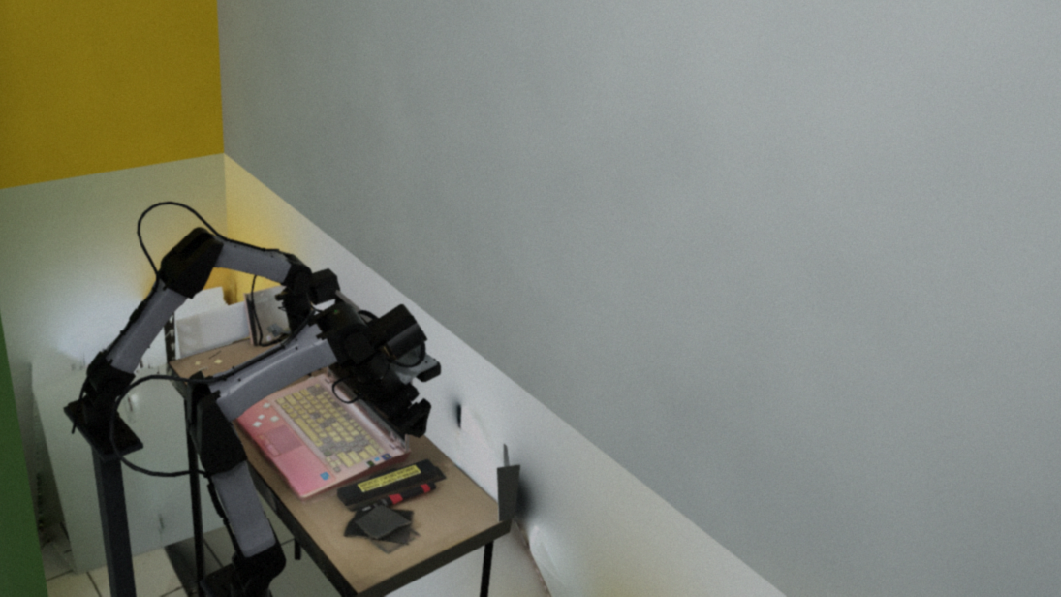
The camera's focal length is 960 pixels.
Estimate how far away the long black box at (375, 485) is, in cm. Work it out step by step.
Real span ≈ 20.8 cm
Edge pixels: (338, 498), (434, 466)
Apparent span = √((434 − 338)² + (498 − 466)²) = 101 px
Depth = focal length × real span ÷ apparent span = 960 × 20.8 ÷ 101 = 197.7 cm
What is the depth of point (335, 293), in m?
2.150
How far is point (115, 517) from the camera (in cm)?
210.5
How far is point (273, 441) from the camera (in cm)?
202.2
